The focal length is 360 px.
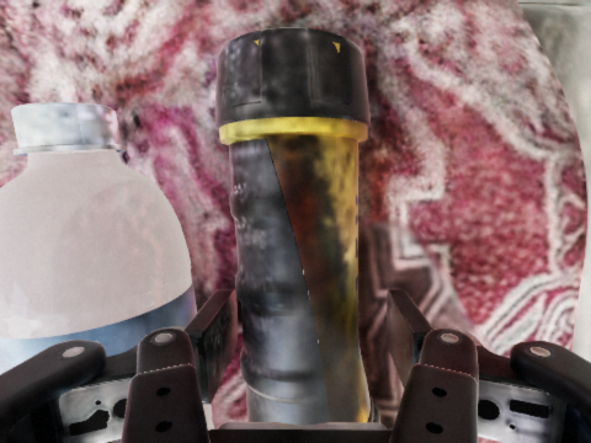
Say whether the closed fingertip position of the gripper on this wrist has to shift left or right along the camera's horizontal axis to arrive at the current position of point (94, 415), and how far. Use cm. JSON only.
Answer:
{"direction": "left", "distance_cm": 5.2}

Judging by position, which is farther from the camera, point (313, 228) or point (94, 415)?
point (313, 228)

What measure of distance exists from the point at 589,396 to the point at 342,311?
0.065 meters

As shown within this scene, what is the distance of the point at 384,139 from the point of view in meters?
0.129

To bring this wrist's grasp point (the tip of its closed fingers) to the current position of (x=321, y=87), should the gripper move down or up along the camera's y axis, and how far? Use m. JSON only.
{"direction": "up", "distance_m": 0.072}

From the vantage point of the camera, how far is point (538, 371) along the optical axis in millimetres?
73

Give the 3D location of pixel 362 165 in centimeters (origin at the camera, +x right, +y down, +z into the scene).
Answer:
(2.5, -2.1, 13.3)

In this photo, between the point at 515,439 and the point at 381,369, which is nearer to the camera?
the point at 515,439

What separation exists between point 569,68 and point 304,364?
165mm

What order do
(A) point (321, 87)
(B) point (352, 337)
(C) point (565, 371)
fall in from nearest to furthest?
(C) point (565, 371) < (A) point (321, 87) < (B) point (352, 337)

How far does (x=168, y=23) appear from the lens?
0.421 feet

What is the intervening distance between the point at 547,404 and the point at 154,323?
10.6 centimetres

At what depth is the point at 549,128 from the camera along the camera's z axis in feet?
0.365

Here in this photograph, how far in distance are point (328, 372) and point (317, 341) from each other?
0.012 metres

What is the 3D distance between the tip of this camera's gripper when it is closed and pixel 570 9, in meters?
0.187

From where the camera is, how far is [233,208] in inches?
4.59

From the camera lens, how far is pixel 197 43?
128 millimetres

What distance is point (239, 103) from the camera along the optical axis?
0.105 meters

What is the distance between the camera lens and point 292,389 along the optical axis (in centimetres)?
11.1

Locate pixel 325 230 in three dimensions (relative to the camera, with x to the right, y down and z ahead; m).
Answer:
(0.009, 0.003, 0.108)

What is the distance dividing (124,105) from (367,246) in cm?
10.5

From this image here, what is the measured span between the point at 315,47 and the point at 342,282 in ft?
0.231

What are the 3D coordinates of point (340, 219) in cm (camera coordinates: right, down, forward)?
(1.4, -0.1, 11.1)

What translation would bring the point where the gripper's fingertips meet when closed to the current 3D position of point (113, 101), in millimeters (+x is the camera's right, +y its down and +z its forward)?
(-75, -80, 1)

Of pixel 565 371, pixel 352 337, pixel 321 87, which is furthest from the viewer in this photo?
pixel 352 337

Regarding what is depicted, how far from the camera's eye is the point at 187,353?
0.083m
